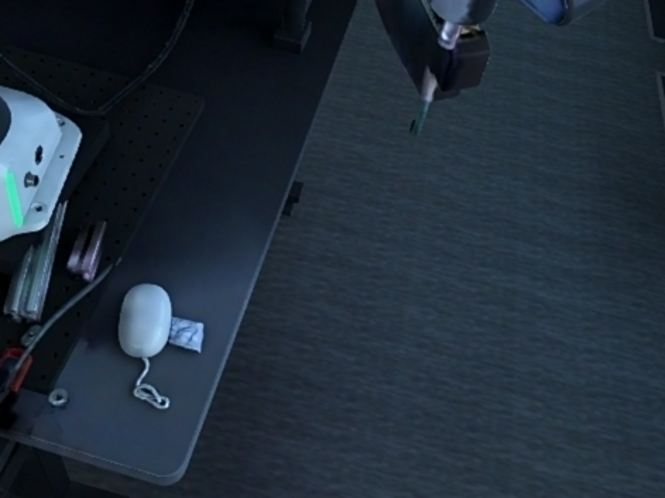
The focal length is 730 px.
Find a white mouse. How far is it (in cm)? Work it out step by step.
Position in the image: (136, 316)
Endpoints: (143, 398), (145, 283)
Size in the image = √((145 − 143)² + (398 − 283)²) = 115 px
Actual size ≈ 12.5 cm
Depth = focal length × actual size ÷ size in the image = 730 × 12.5 ÷ 115 = 79.3 cm
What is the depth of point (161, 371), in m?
0.77
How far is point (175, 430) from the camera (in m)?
0.73
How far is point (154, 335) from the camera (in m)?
0.77
